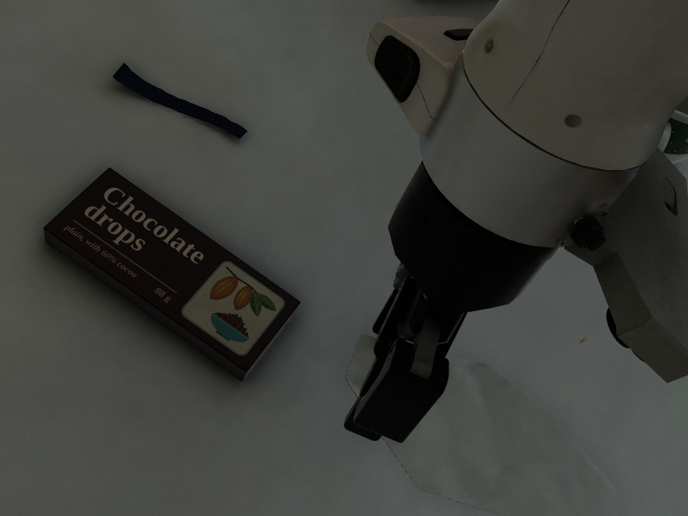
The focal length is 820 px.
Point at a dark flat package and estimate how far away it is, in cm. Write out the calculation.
Position in the image: (115, 249)
Edges: (72, 201), (272, 342)
Size in the image = sqrt((272 - 72)^2 + (342 - 201)^2) = 245 px
Actual size ≈ 15.6 cm
Depth = focal length * actual size / size in the image = 820 * 15.6 / 245 = 52.2 cm
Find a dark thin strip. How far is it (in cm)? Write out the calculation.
Position in the image: (186, 106)
Edges: (117, 71), (241, 137)
Size in the image = sqrt((241 - 117)^2 + (137 - 71)^2) = 140 px
Actual size ≈ 9.8 cm
Depth = focal length * actual size / size in the image = 820 * 9.8 / 140 = 57.4 cm
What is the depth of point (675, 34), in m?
0.266
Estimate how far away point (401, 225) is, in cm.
38.0
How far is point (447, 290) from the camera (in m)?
0.371
